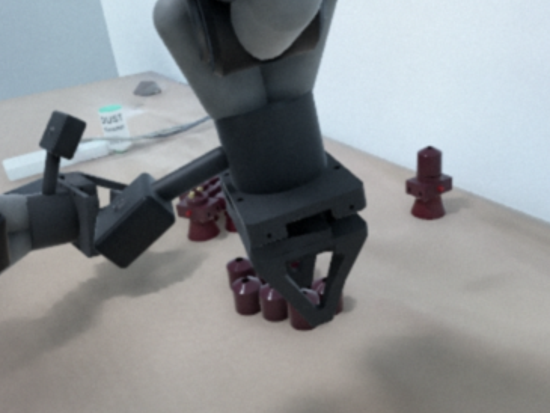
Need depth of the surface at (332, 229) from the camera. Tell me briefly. Roughly 27.5 centimetres from the viewpoint.
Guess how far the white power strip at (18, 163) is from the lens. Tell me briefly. Looks like 95.4 centimetres.
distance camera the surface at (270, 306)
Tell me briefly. Roughly 46.4 centimetres.
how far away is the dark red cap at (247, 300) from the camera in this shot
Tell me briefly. Approximately 47.7 centimetres.
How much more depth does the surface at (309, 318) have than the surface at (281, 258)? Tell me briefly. By about 4.6 centimetres.
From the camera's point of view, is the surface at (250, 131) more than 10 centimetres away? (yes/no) Yes.
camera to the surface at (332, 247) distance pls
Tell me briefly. Maybe 27.5 centimetres.
